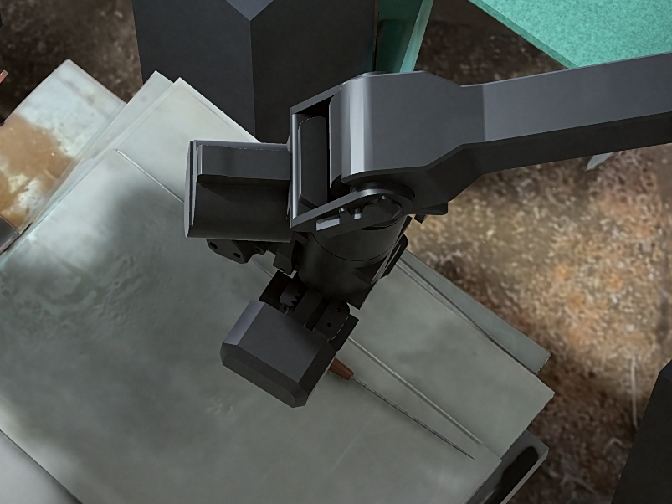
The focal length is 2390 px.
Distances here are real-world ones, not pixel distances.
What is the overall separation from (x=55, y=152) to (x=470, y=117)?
0.506 meters

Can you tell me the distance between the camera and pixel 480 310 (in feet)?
5.400

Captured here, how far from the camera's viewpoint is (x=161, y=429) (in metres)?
1.598

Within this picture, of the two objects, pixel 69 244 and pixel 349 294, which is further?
pixel 69 244

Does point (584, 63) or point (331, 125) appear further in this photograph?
point (584, 63)

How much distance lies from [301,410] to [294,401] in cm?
15.7

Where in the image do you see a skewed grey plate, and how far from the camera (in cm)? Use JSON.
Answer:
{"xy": [518, 347], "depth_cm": 163.5}

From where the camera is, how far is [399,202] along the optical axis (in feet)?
4.313

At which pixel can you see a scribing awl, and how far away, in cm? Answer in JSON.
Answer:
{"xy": [343, 370], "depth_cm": 160.7}

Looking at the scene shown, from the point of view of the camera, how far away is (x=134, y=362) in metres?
1.617

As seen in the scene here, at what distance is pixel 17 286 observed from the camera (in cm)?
163.9

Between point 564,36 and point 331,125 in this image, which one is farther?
point 564,36

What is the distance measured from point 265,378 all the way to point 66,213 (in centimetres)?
28.2

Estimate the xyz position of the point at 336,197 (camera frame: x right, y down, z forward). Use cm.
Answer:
(0.0, -3.1, 133.6)

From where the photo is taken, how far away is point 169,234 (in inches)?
65.19

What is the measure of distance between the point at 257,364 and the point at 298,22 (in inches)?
18.81

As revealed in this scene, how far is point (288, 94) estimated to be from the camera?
6.364ft

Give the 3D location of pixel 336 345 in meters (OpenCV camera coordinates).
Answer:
(0.001, 0.058, 1.483)

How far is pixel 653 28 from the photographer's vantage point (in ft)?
6.138

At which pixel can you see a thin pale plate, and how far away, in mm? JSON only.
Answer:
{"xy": [162, 97], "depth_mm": 1708}
